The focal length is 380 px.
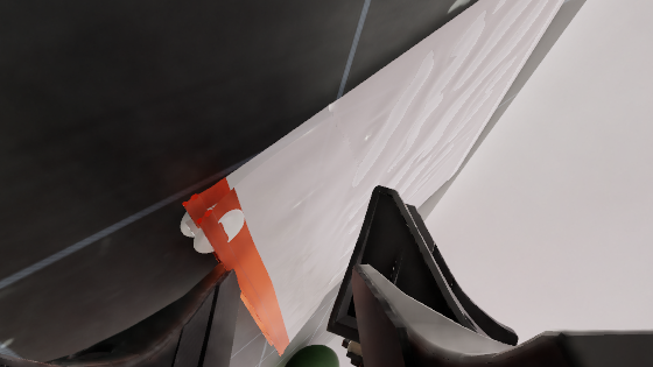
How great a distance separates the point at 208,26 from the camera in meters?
0.072

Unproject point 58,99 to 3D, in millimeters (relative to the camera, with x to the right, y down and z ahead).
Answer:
(-43, -14, 61)

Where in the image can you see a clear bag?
(435, 112)

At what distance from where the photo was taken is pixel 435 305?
7.65 inches

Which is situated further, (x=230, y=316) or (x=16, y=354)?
(x=230, y=316)

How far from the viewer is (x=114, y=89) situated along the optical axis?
0.067 meters

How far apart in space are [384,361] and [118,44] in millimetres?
93

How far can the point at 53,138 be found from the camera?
0.064 m

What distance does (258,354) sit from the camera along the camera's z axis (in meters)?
0.339

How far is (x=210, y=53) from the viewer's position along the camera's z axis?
7.6 centimetres

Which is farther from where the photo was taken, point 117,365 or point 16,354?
point 16,354

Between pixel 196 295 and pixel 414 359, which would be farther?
pixel 196 295

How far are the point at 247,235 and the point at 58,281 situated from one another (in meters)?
0.054

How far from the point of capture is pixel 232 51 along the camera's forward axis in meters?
0.080

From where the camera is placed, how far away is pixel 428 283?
0.197 m

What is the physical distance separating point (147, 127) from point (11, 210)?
28 mm

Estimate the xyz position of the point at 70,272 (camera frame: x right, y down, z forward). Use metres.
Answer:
(-0.061, 0.021, 0.090)

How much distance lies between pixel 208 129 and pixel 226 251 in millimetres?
44
